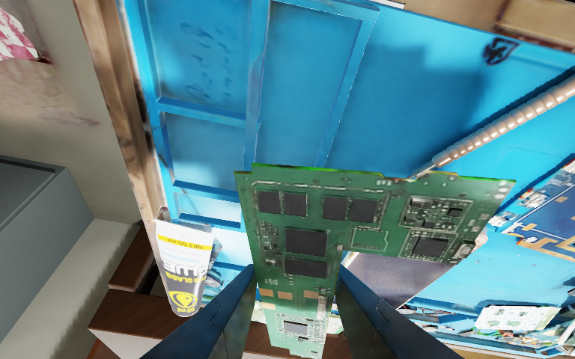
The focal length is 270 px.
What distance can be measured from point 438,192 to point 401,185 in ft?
0.04

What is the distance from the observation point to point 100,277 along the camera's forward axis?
1.47m

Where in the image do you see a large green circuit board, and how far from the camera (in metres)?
[278, 219], 0.103 metres

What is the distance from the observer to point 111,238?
5.360 feet

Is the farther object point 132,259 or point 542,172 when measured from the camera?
point 132,259

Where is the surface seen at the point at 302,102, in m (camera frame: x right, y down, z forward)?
(0.007, -0.038, 0.131)

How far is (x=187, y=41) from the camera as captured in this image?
0.381 feet

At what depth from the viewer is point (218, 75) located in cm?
12.5

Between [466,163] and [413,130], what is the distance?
39 mm

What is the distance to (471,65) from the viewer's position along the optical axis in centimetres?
11.3

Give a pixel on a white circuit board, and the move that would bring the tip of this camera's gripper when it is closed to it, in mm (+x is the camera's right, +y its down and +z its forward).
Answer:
(518, 315), offset (218, 85, 117)

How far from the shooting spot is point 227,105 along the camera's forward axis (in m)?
0.14

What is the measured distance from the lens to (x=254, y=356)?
1.719ft

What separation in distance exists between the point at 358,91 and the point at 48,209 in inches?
67.37

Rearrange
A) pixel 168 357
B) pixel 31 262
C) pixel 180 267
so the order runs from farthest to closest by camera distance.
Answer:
pixel 31 262, pixel 180 267, pixel 168 357

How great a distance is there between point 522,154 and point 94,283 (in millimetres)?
1838

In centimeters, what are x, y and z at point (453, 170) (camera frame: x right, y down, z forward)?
(9.4, -0.5, 15.2)

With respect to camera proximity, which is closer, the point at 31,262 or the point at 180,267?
the point at 180,267

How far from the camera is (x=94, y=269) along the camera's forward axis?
4.906ft
